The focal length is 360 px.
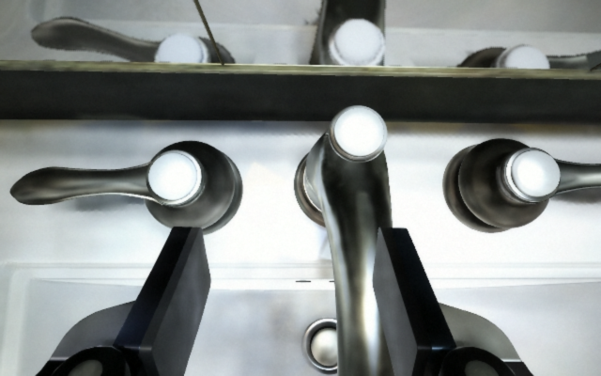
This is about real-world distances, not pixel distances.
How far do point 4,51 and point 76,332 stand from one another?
0.132 meters

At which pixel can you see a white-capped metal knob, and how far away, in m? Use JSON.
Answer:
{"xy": [350, 125], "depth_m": 0.163}

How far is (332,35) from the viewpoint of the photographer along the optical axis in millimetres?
129

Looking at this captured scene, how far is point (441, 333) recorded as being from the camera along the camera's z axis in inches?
2.65

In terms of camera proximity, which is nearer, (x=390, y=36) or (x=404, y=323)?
(x=404, y=323)

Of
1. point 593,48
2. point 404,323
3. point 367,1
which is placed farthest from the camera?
point 593,48

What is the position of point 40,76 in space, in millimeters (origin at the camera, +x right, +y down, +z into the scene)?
(-146, -63, 205)

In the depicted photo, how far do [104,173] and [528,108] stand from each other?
0.873 feet

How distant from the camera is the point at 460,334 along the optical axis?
0.071m

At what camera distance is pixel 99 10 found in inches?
4.61

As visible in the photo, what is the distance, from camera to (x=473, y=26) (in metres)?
0.123

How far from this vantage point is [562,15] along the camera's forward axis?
0.116 meters

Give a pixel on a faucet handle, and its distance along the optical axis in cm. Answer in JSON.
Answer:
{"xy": [162, 176], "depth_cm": 20.0}

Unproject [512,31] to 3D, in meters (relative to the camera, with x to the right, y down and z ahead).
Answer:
(0.073, -0.054, 0.125)

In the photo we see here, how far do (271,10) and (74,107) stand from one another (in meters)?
0.200

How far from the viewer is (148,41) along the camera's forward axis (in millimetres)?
135

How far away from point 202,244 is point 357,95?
0.158 m

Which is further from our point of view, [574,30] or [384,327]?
[574,30]

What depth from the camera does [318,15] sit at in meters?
0.118
